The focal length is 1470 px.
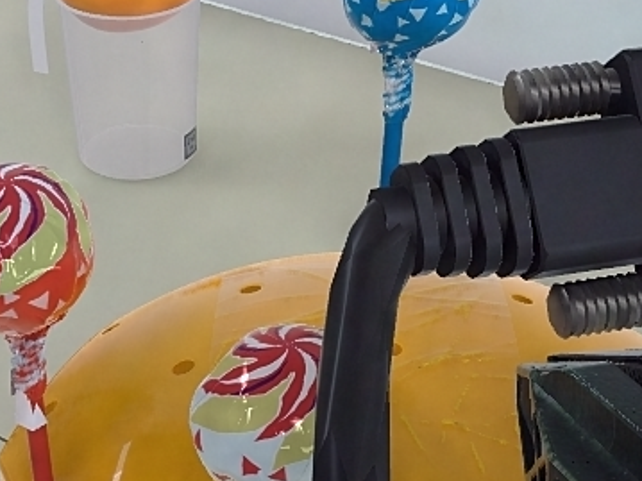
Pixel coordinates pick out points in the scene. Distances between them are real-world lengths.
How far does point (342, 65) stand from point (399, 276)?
79.5 centimetres

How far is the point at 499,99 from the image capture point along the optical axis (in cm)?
86.6

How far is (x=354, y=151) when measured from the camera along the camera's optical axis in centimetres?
80.9

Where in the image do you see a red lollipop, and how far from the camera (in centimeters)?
(2, 272), 21.9 centimeters

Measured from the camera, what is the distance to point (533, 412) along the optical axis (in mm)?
216

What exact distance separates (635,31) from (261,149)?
0.719 ft

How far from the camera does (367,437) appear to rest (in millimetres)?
108

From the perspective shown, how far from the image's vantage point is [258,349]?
0.630ft

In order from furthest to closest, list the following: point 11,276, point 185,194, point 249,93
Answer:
point 249,93 > point 185,194 > point 11,276

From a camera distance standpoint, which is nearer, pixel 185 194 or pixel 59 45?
pixel 185 194

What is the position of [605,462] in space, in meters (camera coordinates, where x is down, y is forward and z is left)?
(0.029, 0.197, -0.037)

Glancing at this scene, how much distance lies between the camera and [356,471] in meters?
0.106

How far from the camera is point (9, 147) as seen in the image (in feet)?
2.644

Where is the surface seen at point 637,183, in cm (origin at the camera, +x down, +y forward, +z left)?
(-0.5, 12.0, -2.5)

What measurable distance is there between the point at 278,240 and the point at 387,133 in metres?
0.440

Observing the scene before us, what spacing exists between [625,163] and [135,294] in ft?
1.896

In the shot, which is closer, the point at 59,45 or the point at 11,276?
the point at 11,276

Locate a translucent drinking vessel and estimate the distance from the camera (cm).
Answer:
[113, 97], 74.6 cm

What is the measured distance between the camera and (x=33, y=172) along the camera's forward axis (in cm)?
22.8
